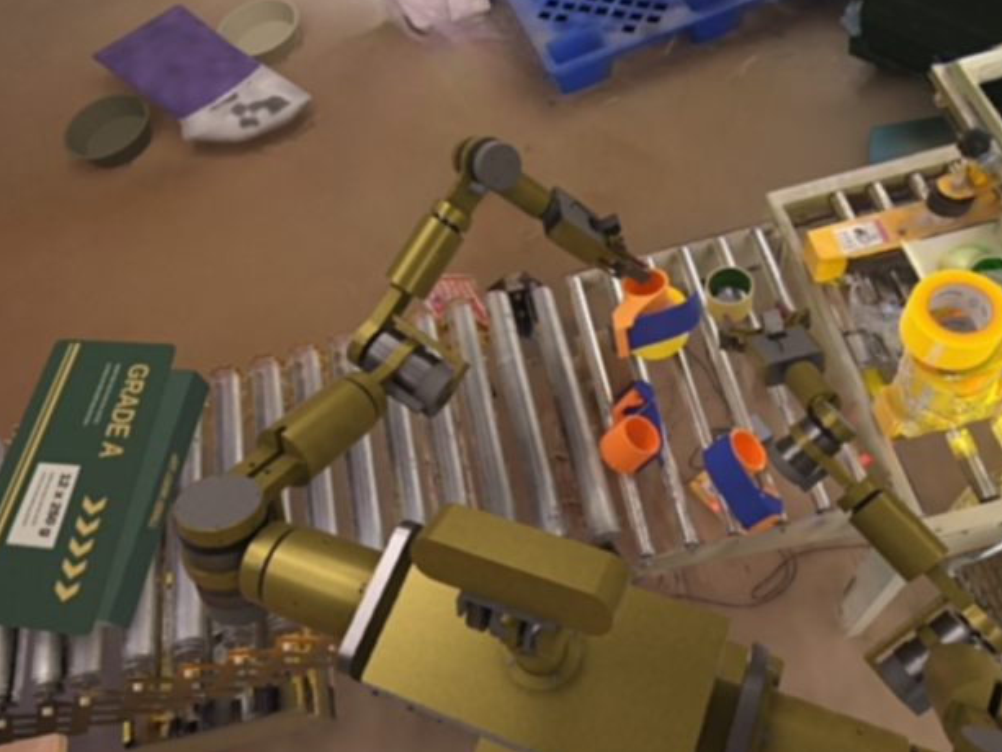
Does the dark green carton at pixel [30, 548] measure less than 21 cm from side to side?
(a) No
(b) Yes
=> a
Length of the dark green carton at pixel [30, 548]?
(a) 50.7 cm
(b) 76.1 cm
(c) 114.2 cm
=> a
Estimate how far from the lens the yellow tape roll at pixel [948, 344] is.
(a) 101.6 cm
(b) 173.3 cm
=> a
What's the z-distance of the dark green carton at pixel [30, 548] from the camera?
(a) 227.5 cm
(b) 700.1 cm
(c) 129.7 cm
(d) 399.1 cm
=> c
